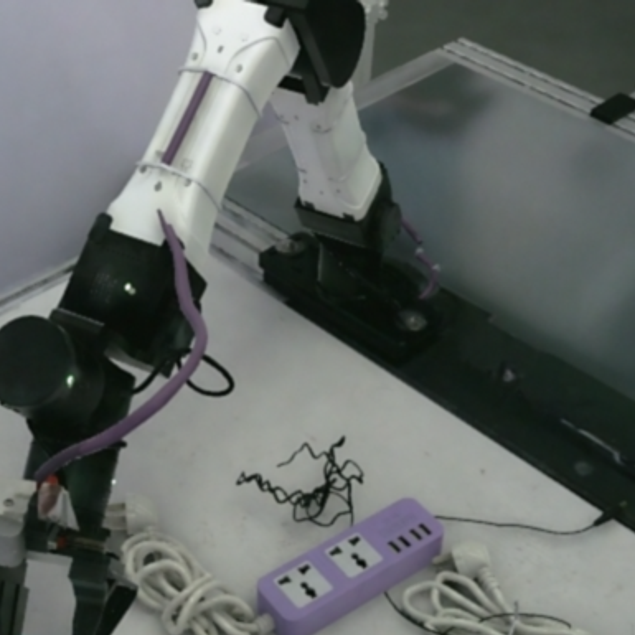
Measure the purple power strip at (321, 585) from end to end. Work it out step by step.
Physical span ≈ 17.2 cm
Edges: (255, 623), (438, 521)
Apparent span = √((438 - 255)² + (623 - 521)²) = 210 px
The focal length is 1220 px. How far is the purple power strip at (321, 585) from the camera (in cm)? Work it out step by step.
Distance = focal length · physical span / apparent span = 1220 · 17.2 / 210 = 99.9 cm
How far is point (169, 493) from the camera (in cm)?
104.7
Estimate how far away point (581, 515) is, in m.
1.040
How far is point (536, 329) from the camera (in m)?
1.221
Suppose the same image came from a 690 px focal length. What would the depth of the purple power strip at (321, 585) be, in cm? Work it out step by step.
Distance = focal length · physical span / apparent span = 690 · 17.2 / 210 = 56.5 cm
